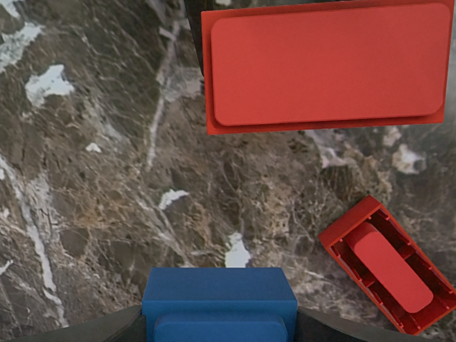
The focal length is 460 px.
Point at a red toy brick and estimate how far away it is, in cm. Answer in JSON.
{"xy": [336, 54], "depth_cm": 11.6}
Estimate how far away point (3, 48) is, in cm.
21.8
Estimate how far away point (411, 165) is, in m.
0.221
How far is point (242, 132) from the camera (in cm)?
12.8
